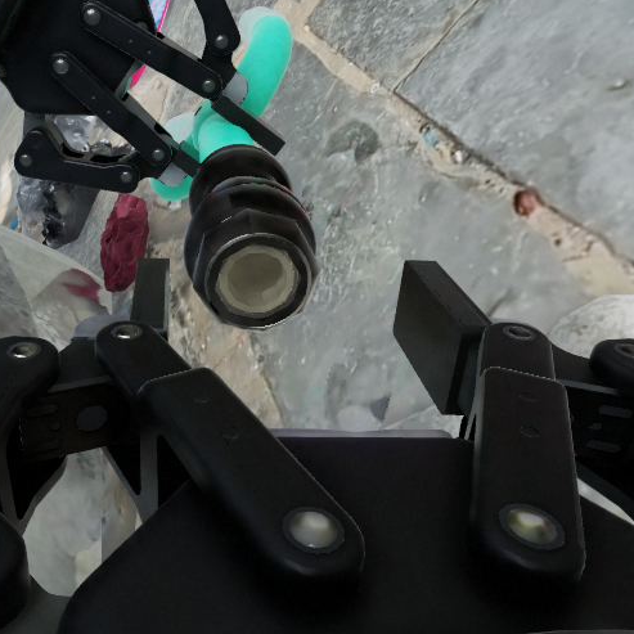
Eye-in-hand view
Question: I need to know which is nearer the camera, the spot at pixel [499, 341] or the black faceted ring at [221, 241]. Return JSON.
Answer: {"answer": "spot at pixel [499, 341]"}

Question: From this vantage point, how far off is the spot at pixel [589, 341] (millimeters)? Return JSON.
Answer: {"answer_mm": 325}

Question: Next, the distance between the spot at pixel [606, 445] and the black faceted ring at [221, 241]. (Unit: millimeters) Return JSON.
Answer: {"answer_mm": 94}

